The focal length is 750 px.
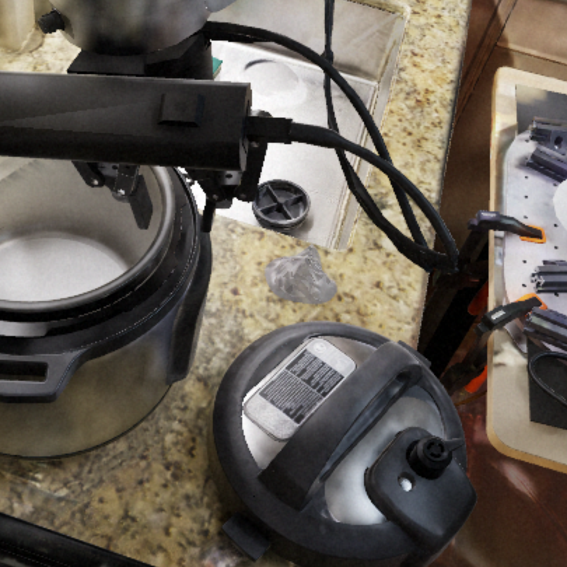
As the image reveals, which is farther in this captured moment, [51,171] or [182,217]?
[51,171]

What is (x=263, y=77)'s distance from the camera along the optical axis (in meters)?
1.22

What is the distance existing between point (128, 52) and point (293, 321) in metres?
0.43

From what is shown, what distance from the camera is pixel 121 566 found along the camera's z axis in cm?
52.7

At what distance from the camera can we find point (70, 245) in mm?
664

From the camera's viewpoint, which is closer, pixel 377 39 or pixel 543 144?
pixel 543 144

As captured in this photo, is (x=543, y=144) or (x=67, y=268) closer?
(x=67, y=268)

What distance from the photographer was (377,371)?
617 millimetres

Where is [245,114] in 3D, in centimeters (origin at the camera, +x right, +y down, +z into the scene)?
(-1.8, -7.9, 34.8)

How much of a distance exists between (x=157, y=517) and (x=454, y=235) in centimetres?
131.3

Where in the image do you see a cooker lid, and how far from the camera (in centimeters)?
[340,447], 61.6 centimeters

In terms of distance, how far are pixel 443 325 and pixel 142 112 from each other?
114.7 centimetres

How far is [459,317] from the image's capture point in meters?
1.39

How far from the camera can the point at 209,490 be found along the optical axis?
0.63 metres

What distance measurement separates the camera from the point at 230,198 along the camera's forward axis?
499 mm

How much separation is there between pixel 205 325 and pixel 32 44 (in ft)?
1.57

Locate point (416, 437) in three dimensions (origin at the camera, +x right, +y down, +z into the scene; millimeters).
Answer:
(108, 126, 633)

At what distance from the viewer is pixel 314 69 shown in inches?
49.44
